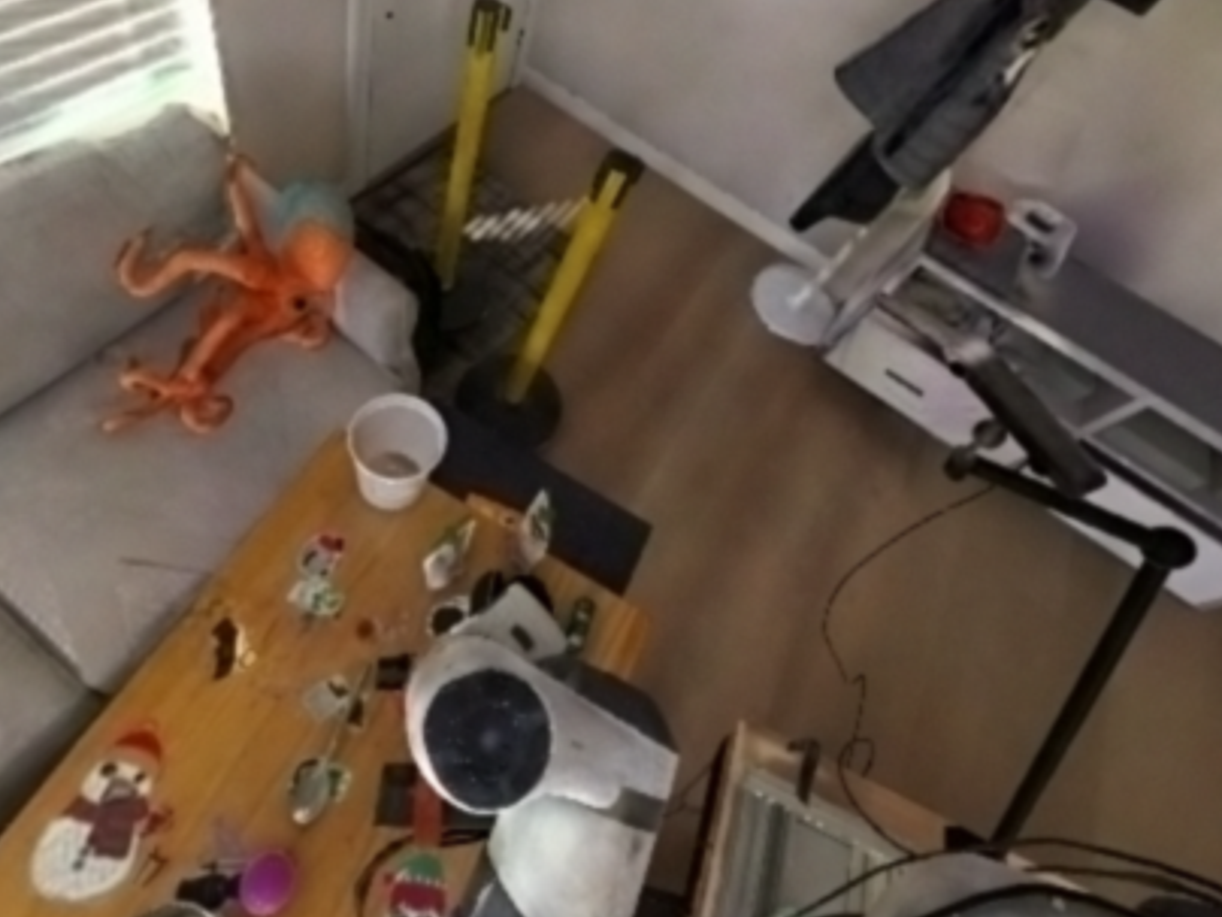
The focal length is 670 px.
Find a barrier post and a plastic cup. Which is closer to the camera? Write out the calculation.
Barrier post: at (491, 379), depth ≈ 209.4 cm
Plastic cup: at (385, 452), depth ≈ 94.1 cm
Compare the depths: 94.1 < 209.4
Answer: plastic cup
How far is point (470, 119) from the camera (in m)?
1.74
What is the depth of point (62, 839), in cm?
65.3
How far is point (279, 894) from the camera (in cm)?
63.4
